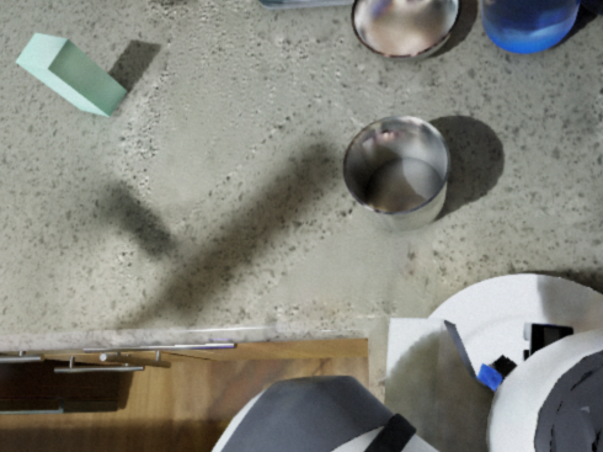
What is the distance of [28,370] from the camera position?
122.6 cm

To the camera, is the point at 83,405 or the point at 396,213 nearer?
the point at 396,213

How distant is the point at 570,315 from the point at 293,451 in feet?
1.244

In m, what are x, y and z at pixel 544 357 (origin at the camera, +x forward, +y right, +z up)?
(0.201, 0.083, -0.045)

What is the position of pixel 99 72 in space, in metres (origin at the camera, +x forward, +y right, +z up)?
(0.676, -0.231, 0.175)

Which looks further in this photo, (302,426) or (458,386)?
(458,386)

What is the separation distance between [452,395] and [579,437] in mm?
177

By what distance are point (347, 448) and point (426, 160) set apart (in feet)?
1.360

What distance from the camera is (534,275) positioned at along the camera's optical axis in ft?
1.709

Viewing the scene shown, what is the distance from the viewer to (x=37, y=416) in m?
1.614

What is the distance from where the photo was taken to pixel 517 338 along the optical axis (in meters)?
0.526

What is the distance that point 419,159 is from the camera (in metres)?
0.597

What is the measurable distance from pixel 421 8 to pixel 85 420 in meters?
1.387

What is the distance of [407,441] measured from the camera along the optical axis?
0.760 ft

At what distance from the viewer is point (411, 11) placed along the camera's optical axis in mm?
649

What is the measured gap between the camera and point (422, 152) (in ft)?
1.897

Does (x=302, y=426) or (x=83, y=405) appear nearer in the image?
(x=302, y=426)
